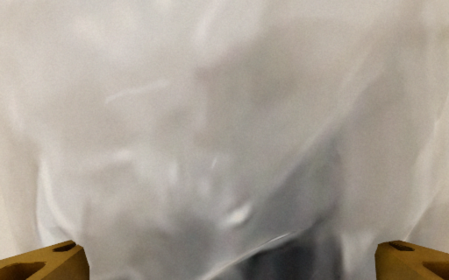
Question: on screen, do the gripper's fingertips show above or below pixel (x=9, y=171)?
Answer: below

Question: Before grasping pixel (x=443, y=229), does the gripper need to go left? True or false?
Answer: false

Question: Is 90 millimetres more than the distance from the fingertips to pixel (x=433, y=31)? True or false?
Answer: false

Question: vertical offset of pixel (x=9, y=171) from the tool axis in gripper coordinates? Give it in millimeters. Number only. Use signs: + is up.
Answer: 22

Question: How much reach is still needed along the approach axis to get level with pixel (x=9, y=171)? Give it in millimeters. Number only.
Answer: 16

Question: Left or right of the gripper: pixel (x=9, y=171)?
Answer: left

